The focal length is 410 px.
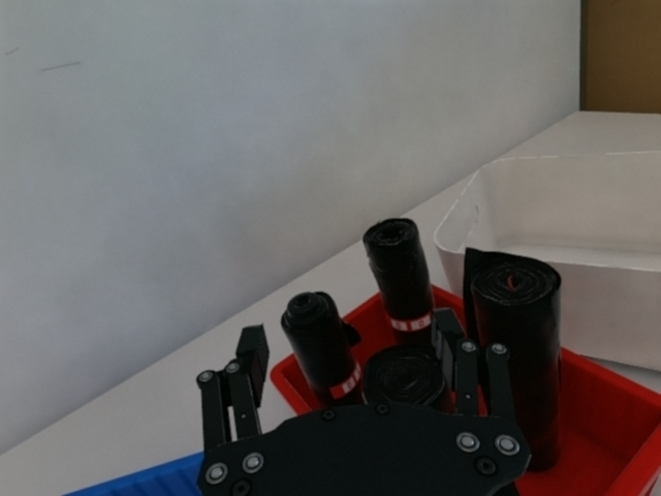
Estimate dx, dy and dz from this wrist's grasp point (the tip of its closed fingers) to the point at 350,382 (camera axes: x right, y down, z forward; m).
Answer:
(0.007, 0.065, 0.123)

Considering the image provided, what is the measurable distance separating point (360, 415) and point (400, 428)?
0.012 m

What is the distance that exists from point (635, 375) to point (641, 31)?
663 millimetres

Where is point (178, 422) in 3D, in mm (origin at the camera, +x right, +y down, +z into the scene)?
(-165, 189, 444)

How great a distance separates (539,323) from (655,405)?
0.318 feet

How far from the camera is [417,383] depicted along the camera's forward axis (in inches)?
8.02

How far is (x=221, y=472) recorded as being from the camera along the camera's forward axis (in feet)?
0.367

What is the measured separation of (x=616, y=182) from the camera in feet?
1.418

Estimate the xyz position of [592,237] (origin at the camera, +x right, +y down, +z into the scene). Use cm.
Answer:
(30.2, -1.3, 47.2)

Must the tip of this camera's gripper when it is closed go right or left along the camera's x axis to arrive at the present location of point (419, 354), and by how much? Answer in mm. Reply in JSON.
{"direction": "right", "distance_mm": 40}

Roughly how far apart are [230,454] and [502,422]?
7.8cm

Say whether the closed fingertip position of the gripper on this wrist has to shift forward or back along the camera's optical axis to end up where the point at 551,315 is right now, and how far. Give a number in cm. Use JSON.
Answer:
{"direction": "forward", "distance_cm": 4.5}

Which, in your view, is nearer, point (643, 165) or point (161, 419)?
point (643, 165)

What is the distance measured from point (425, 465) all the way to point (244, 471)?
0.160ft

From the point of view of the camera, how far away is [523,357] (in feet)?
0.774

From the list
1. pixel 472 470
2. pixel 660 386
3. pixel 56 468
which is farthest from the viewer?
pixel 56 468

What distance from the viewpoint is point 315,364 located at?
28.9cm

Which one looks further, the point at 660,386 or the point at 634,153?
the point at 634,153

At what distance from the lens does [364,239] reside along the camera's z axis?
33.1cm

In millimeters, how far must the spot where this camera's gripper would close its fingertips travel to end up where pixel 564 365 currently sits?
198

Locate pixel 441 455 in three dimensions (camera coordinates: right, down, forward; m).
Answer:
(0.030, 0.056, 0.110)

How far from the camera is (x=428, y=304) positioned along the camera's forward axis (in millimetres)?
341

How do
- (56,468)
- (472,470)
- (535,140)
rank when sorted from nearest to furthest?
(472,470) < (56,468) < (535,140)

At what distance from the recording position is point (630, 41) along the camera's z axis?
2.371ft

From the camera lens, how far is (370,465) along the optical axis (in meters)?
0.109

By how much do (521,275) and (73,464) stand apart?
48.4cm

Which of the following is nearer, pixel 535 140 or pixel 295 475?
pixel 295 475
